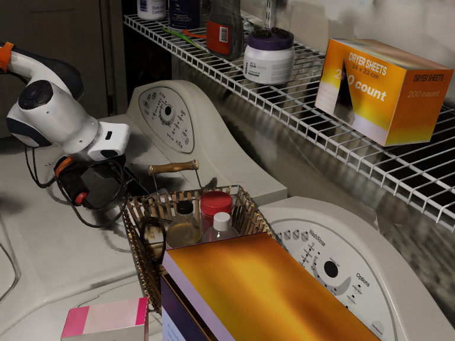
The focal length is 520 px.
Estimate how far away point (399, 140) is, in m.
0.81
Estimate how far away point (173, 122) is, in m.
1.39
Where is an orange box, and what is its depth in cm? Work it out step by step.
Position in the image: (384, 76)
Endpoints: (321, 72), (438, 114)
Size in the image = √((438 - 321)² + (114 - 72)²) = 124 px
Physical size ≈ 20.2 cm
Distance from the camera = focal length × physical size / size in the image = 520 × 20.2 / 124 = 84.7 cm
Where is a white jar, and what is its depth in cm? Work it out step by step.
Position in the image: (277, 61)
Endpoints: (243, 64), (293, 65)
Size in the image = √((293 - 243)² + (65 - 64)²) = 50 px
Physical size ≈ 10.1 cm
Distance from the camera = focal length × physical size / size in the image = 520 × 10.1 / 50 = 105.0 cm
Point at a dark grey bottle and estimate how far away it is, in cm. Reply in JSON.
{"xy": [228, 17], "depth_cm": 112.3}
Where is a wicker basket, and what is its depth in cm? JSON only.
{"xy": [152, 277], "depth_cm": 94.9}
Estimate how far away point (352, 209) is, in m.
1.35
